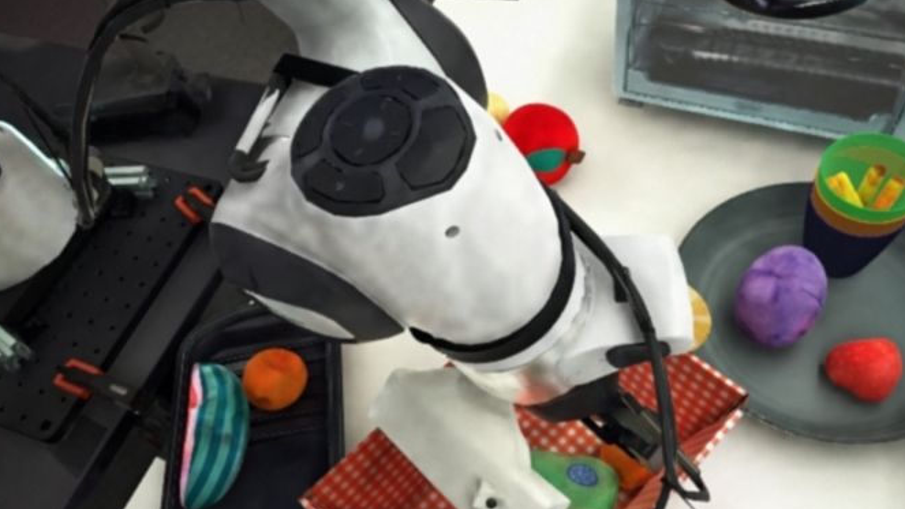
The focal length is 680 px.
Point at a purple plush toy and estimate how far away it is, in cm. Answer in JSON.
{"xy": [774, 289], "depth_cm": 54.1}
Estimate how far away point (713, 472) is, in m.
0.541
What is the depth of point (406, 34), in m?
0.336
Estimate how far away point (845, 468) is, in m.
0.530
